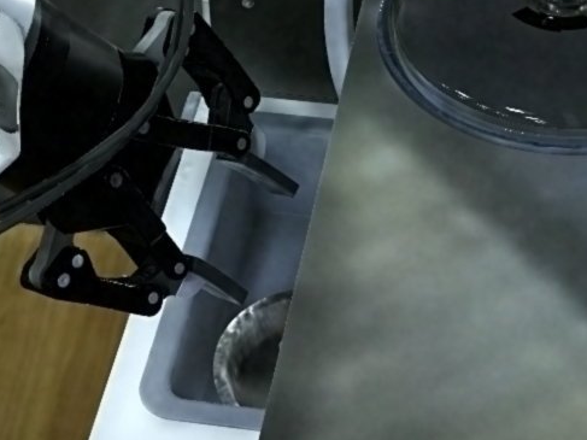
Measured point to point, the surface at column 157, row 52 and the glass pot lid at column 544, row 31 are twenty-four centimetres apart.
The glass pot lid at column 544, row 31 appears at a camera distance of fifty-five centimetres.
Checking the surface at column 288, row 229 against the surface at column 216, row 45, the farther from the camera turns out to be the surface at column 288, row 229.
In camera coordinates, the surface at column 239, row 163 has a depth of seventy-eight centimetres.
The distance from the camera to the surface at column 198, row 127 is seventy-five centimetres.
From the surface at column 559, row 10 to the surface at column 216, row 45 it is twenty-three centimetres.
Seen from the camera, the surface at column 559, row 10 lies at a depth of fifty-six centimetres.
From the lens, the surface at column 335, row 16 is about seventy-two centimetres away.
